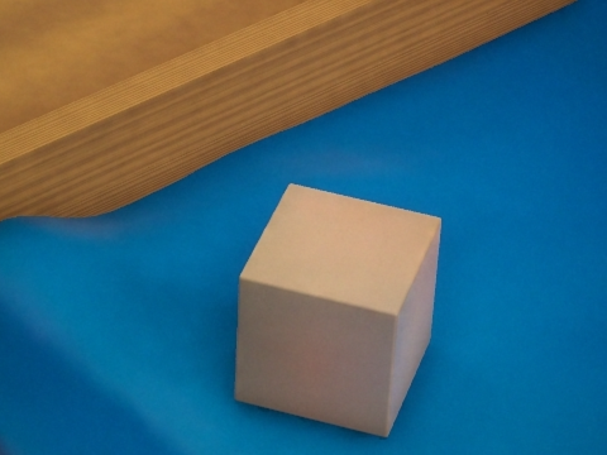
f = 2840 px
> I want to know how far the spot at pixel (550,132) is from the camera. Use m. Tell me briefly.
Roughly 0.600 m.
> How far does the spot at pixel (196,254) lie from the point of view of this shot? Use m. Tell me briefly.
Looks like 0.558 m.
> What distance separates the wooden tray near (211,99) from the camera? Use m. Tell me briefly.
Depth: 0.573 m.
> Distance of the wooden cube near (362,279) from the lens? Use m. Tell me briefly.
Close to 0.510 m.
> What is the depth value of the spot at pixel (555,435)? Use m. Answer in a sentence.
The spot at pixel (555,435) sits about 0.525 m away.
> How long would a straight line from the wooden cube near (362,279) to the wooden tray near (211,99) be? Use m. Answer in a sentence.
They're about 0.077 m apart.
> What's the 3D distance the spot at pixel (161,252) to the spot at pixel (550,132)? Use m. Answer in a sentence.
My estimate is 0.095 m.
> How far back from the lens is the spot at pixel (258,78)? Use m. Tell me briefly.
0.579 m from the camera.
